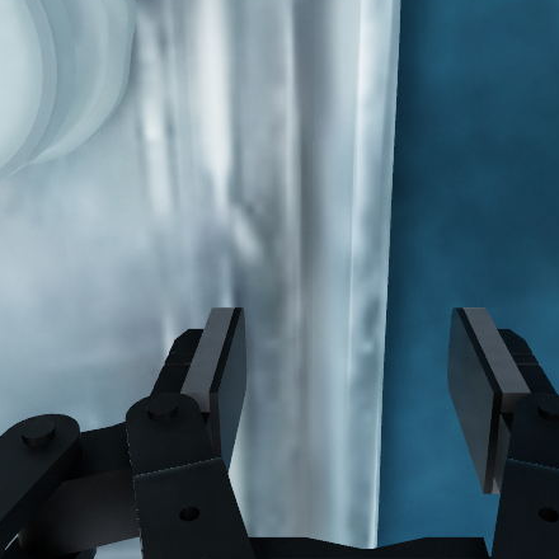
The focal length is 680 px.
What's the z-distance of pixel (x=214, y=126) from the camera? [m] 0.165
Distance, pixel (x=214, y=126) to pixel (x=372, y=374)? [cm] 7.2
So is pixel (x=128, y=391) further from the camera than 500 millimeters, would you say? No.
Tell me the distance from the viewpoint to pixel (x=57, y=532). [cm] 11.2
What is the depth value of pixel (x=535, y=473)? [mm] 91
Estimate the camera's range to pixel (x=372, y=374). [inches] 6.7
